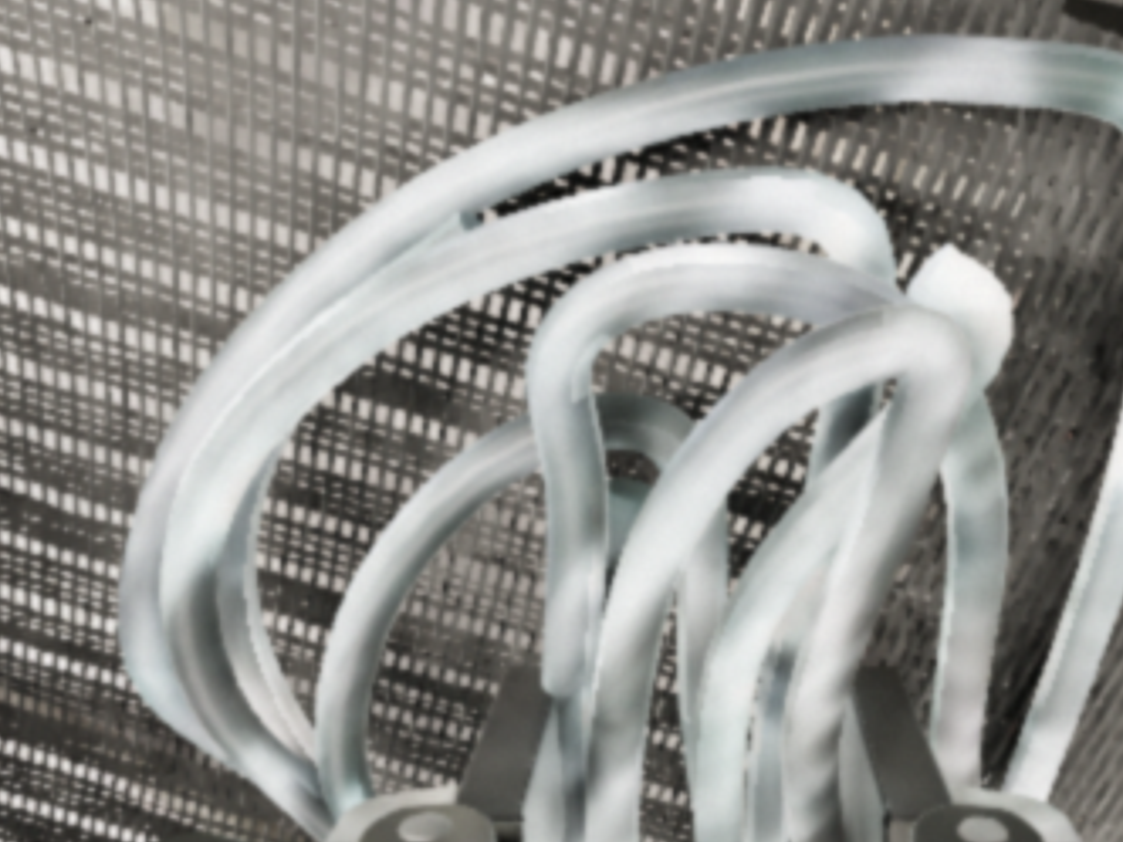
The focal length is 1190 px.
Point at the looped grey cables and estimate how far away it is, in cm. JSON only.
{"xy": [620, 613], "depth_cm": 12.5}
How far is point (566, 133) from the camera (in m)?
0.124
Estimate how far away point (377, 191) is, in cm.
14.0
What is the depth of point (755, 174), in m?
0.118
